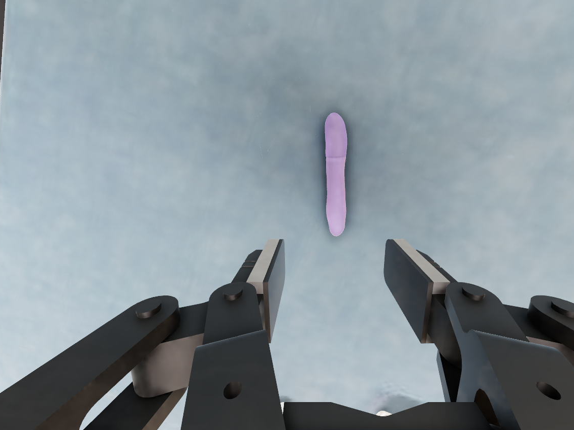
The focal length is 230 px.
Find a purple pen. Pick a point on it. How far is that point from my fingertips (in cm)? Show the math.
Where the fingertips would meet: pixel (336, 264), depth ≈ 10.2 cm
Purple pen: pixel (338, 188), depth ≈ 16.9 cm
Forward = object depth − fingertip depth = 16.9 − 10.2 = 6.7 cm
Right of the fingertips ≈ 0.9 cm
Down from the fingertips ≈ -3.7 cm
Straight-line distance = √(forward² + right² + down²) = √(6.7² + 0.9² + (-3.7)²) = 7.7 cm
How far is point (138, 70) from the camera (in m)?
0.168
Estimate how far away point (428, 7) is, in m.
0.154
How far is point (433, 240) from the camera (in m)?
0.188
